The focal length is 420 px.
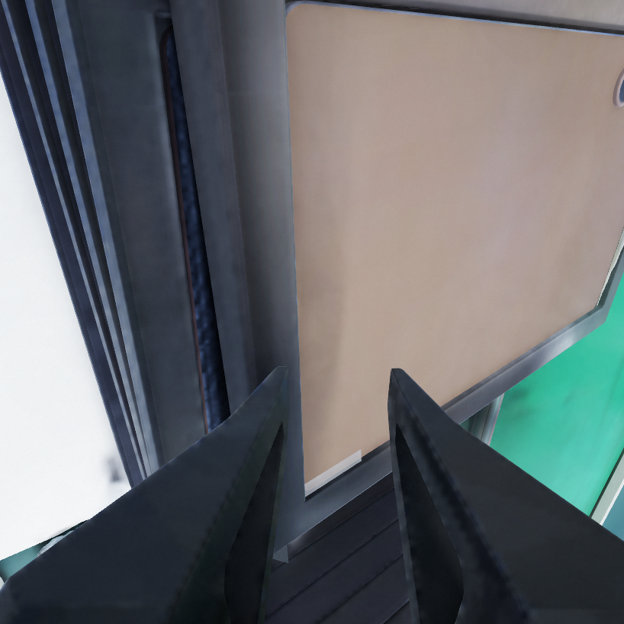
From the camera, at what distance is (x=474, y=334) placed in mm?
208

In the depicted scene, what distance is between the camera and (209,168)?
107 millimetres

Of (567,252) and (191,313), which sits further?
(567,252)

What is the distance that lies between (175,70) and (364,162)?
0.182ft

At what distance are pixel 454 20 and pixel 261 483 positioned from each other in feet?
0.453

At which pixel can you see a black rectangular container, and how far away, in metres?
(127, 24), 0.096 metres

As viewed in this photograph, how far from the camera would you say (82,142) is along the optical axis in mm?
119

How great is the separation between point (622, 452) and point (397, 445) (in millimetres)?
1379

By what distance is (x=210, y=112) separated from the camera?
9.6 cm

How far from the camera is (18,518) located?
253 mm

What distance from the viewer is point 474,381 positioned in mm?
230

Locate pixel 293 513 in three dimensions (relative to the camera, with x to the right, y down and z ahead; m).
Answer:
(-0.007, 0.080, 0.175)

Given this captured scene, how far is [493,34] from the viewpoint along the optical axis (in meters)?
0.130

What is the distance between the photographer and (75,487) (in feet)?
0.859

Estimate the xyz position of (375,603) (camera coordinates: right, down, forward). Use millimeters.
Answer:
(45, 203, 304)

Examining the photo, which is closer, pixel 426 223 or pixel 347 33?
pixel 347 33

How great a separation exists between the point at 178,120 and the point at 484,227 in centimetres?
12.4

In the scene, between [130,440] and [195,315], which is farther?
[130,440]
